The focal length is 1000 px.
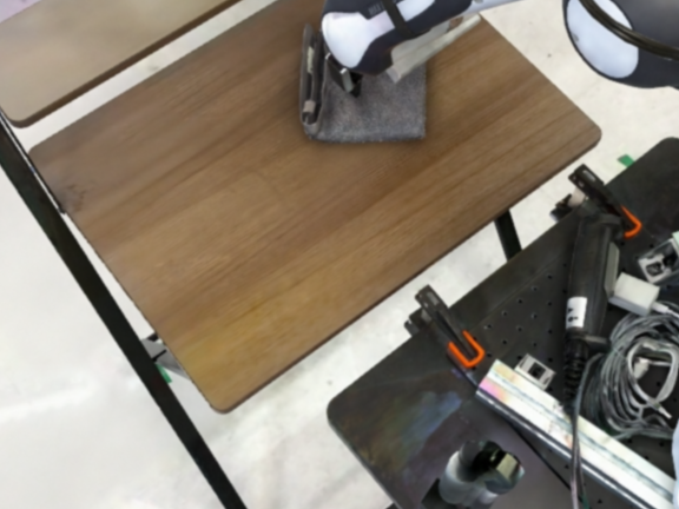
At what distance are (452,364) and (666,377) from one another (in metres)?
0.25

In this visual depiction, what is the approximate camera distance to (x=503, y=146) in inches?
51.92

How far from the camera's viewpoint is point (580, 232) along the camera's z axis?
1.21 meters

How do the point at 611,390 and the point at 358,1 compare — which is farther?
the point at 611,390

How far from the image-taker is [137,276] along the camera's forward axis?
4.050 ft

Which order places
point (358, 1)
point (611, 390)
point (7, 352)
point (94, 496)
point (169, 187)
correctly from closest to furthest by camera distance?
1. point (358, 1)
2. point (611, 390)
3. point (169, 187)
4. point (94, 496)
5. point (7, 352)

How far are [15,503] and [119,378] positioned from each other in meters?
0.29

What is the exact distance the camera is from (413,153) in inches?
51.70

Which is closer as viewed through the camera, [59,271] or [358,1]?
[358,1]

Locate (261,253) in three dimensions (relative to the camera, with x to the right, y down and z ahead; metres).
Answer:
(-0.098, -0.001, 1.249)

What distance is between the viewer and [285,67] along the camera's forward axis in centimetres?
137.1

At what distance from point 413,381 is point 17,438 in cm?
99.6

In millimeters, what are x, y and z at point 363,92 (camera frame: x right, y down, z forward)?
(33, -219, 1343)

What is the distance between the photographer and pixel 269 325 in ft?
3.96

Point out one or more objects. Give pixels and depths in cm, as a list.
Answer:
- white charger [637,293]: 117.9 cm
- enabling switch [585,329]: 113.7 cm

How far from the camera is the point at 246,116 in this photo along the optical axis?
133.7cm

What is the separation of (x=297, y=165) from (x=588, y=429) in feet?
1.62

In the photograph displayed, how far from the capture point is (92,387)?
6.257 ft
